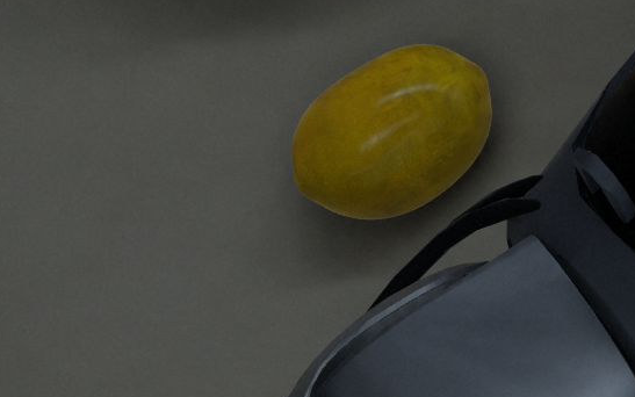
Prompt: How much greater is the camera distance to the surface at 430,117 than to the surface at 581,253? [meters] Digits only.
Response: 0.34

Prompt: Depth of the yellow fruit at 380,121 from the viewer? [meters] Digits only.
Response: 1.41

Prompt: Find the depth of the surface at 510,167. [meters] Digits only.
Response: 1.45

